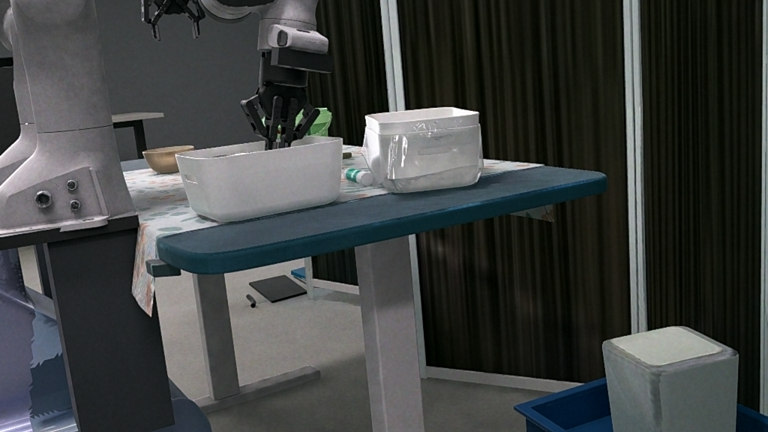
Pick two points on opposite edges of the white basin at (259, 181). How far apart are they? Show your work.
Actual size: about 23.9 cm
Opposite edges: (185, 190), (341, 168)
Size in pixels = sqrt((341 - 185)^2 + (190 - 168)^2) = 158 px
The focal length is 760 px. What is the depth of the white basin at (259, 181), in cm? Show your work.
Depth = focal length * actual size / size in pixels = 760 * 23.9 / 158 = 115.0 cm
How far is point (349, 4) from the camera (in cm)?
271.9
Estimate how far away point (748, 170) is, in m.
1.25
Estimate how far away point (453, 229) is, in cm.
213.2
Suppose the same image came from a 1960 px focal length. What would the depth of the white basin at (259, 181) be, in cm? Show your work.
Depth = focal length * actual size / size in pixels = 1960 * 23.9 / 158 = 296.5 cm
